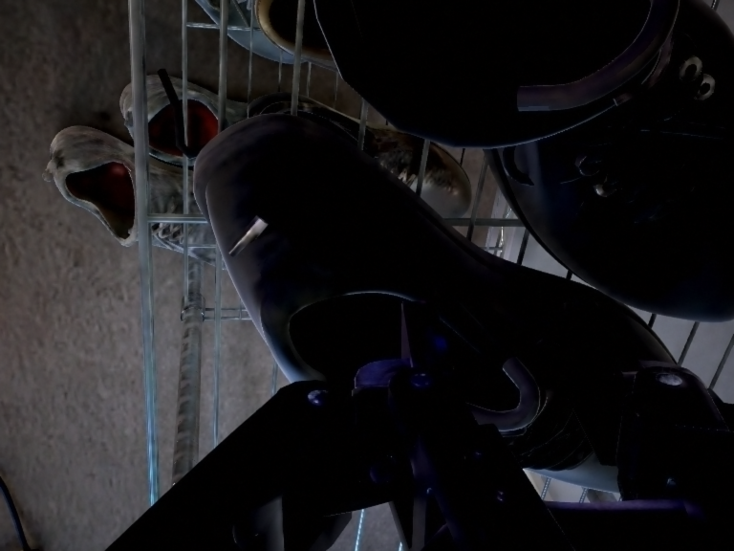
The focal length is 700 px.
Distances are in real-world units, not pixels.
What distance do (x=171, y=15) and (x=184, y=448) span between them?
1.600 feet

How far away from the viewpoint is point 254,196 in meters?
0.25

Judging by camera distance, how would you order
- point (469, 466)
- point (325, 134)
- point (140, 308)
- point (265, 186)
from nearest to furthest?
point (469, 466) < point (265, 186) < point (325, 134) < point (140, 308)

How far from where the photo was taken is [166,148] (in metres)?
0.83

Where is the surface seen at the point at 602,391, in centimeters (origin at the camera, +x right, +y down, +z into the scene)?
(4.7, 2.3, 14.1)

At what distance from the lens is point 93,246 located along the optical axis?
3.042 ft

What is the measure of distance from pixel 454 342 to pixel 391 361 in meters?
0.20

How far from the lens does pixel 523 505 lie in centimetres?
8.8

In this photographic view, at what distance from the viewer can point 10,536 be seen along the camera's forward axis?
116.0cm

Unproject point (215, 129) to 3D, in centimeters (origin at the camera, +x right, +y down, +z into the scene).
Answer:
(-18.4, -17.7, 84.9)

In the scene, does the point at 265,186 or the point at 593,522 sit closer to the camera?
the point at 593,522

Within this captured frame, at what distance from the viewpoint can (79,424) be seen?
107.1 cm

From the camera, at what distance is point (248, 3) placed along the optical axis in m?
0.73

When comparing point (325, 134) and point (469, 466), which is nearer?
point (469, 466)

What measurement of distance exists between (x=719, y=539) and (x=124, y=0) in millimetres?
840

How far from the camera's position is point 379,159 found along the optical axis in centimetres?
67.3

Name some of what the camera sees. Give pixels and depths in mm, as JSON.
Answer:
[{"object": "wire shoe rack", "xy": [188, 451], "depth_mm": 630}]

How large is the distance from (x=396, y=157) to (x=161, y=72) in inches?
16.46
